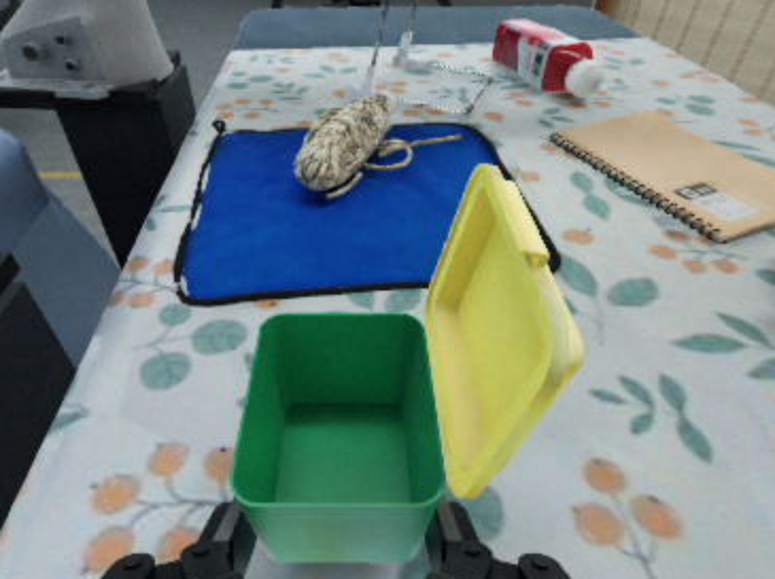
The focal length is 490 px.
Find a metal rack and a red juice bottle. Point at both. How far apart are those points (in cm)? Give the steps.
Metal rack: pixel (368, 85), depth ≈ 60.3 cm
Red juice bottle: pixel (540, 54), depth ≈ 62.4 cm
Offset across the image ≈ 22.6 cm
Depth offset = 62.4 − 60.3 = 2.1 cm
Straight-line distance = √(offset across the image² + depth offset²) = √(22.6² + 2.1²) = 22.7 cm
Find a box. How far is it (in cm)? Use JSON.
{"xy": [370, 486], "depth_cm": 21.4}
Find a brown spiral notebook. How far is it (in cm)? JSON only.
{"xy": [629, 143], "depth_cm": 51.4}
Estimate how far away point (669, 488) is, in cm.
24.3
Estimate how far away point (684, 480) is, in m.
0.246
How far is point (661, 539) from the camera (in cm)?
22.5
